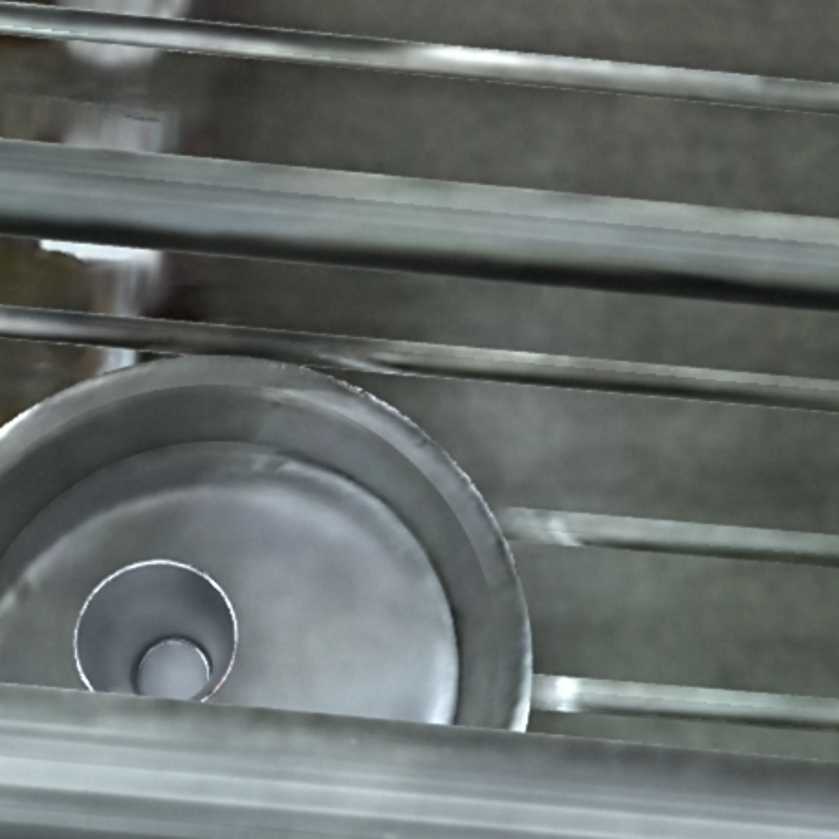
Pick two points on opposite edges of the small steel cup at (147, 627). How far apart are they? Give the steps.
True span ~ 6.4 cm
Opposite edges: (77, 621), (239, 635)
Span in pixels = sqrt((239 - 77)**2 + (635 - 621)**2) = 163 px
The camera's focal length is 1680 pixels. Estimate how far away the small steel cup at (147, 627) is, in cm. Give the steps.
Distance = focal length * true span / span in pixels = 1680 * 6.4 / 163 = 66.0 cm
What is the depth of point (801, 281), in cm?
29.7
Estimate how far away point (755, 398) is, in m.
0.786
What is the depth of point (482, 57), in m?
0.828
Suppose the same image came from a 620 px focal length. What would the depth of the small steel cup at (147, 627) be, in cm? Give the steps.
Distance = focal length * true span / span in pixels = 620 * 6.4 / 163 = 24.3 cm
